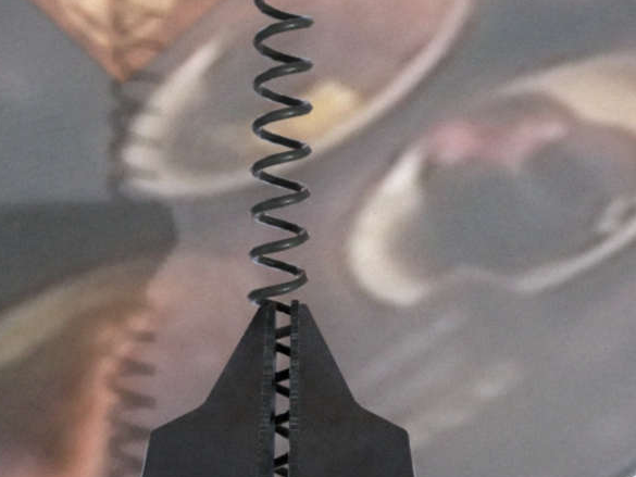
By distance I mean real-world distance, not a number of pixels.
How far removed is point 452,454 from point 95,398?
70 mm

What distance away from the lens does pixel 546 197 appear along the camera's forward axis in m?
0.171

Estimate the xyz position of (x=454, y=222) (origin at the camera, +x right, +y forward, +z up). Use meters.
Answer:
(0.026, 0.171, 0.003)

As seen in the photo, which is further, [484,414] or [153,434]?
[484,414]

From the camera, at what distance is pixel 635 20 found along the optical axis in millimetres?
170

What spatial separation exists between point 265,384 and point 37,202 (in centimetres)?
8.0

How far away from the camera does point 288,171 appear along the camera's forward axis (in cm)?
16.9

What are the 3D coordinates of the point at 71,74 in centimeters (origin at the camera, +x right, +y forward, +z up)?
(-4.7, 16.6, 3.1)

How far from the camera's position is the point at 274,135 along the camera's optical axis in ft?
0.418

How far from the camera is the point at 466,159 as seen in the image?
6.70 inches

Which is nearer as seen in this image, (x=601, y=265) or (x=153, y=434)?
(x=153, y=434)

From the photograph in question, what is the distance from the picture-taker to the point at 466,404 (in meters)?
0.173

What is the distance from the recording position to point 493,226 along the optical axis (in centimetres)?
17.1

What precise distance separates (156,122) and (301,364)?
0.073 metres

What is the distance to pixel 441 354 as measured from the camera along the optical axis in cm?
17.2

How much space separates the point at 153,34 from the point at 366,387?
79 mm
